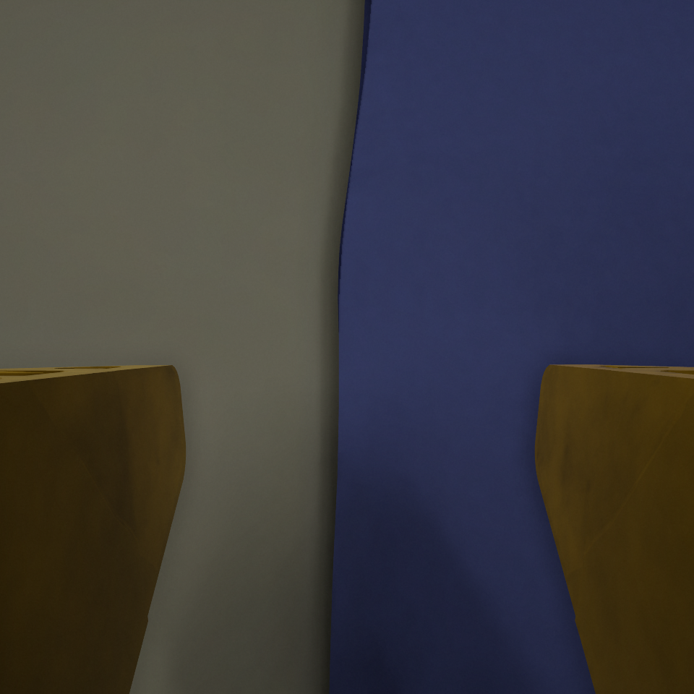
Query: How deep is the spot at pixel [536, 11] relative to the fingertips, in the gripper's pointing direction (inches)?
Result: The spot at pixel [536, 11] is 3 inches ahead.
Query: Is the spot at pixel [543, 281] on the gripper's right or left side?
Result: I'd say right.
Query: Does the spot at pixel [536, 11] appear on the left or right relative to the tool tip?
Result: Easy: right.
Query: So if I just push forward from here, do I pass within 1.3 inches of the spot at pixel [382, 3]?
Result: No.
Query: What's the distance from my viewpoint to the spot at pixel [382, 3] (inches)?
Result: Approximately 6 inches.
